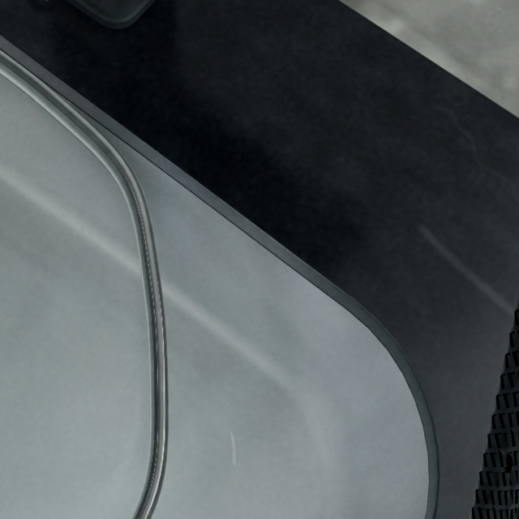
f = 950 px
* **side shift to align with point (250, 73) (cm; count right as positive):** +4.5
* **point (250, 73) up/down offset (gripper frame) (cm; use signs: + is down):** +3.3
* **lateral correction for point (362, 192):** right
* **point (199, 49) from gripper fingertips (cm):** 24.0
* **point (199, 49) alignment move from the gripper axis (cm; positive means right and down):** [+2.6, +2.6]
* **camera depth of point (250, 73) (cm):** 36.0
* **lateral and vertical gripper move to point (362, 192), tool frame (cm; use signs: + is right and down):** [+8.3, +6.5]
